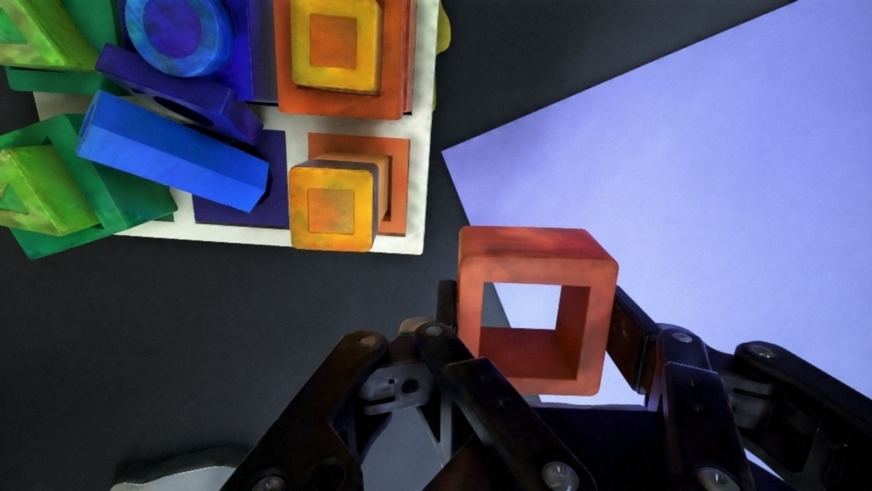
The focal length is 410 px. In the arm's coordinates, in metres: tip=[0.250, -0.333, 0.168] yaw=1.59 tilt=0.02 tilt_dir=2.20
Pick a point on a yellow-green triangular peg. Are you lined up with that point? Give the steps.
Yellow-green triangular peg: at (24, 204)
Going straight down, the gripper lands at: (496, 237)
Gap right in the picture ≈ -0.211 m
Gap up in the picture ≈ 0.034 m
Picture right, in the arm's axes = (cos(yaw), sin(yaw)) = (cos(1.59), sin(1.59)) = (-0.019, 1.000)
Picture up, in the arm's axes = (-sin(yaw), cos(yaw)) = (-1.000, -0.019)
Move = gap right × picture right + gap up × picture up = -0.211 × (-0.019, 1.000) + 0.034 × (-1.000, -0.019) = (-0.030, -0.212) m
Goal = tip + move = (0.250, -0.333) + (-0.030, -0.212) = (0.220, -0.545) m
Length of the move = √((-0.030)² + (-0.212)²) = 0.214 m
Lined up (within 0.02 m)? 0.214 ≥ 0.02, so no
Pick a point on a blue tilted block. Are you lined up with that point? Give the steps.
Blue tilted block: at (203, 158)
Going straight down, the gripper lands at: (496, 237)
Gap right in the picture ≈ -0.149 m
Gap up in the picture ≈ 0.051 m
Picture right, in the arm's axes = (cos(yaw), sin(yaw)) = (cos(1.59), sin(1.59)) = (-0.019, 1.000)
Picture up, in the arm's axes = (-sin(yaw), cos(yaw)) = (-1.000, -0.019)
Move = gap right × picture right + gap up × picture up = -0.149 × (-0.019, 1.000) + 0.051 × (-1.000, -0.019) = (-0.048, -0.150) m
Goal = tip + move = (0.250, -0.333) + (-0.048, -0.150) = (0.202, -0.483) m
Length of the move = √((-0.048)² + (-0.150)²) = 0.157 m
Lined up (within 0.02 m)? 0.157 ≥ 0.02, so no
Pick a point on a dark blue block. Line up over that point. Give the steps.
Dark blue block: at (185, 103)
Going straight down, the gripper lands at: (496, 237)
Gap right in the picture ≈ -0.147 m
Gap up in the picture ≈ 0.075 m
Picture right, in the arm's axes = (cos(yaw), sin(yaw)) = (cos(1.59), sin(1.59)) = (-0.019, 1.000)
Picture up, in the arm's axes = (-sin(yaw), cos(yaw)) = (-1.000, -0.019)
Move = gap right × picture right + gap up × picture up = -0.147 × (-0.019, 1.000) + 0.075 × (-1.000, -0.019) = (-0.072, -0.148) m
Goal = tip + move = (0.250, -0.333) + (-0.072, -0.148) = (0.178, -0.481) m
Length of the move = √((-0.072)² + (-0.148)²) = 0.165 m
Lined up to begin with (within 0.02 m)? 0.165 ≥ 0.02, so no
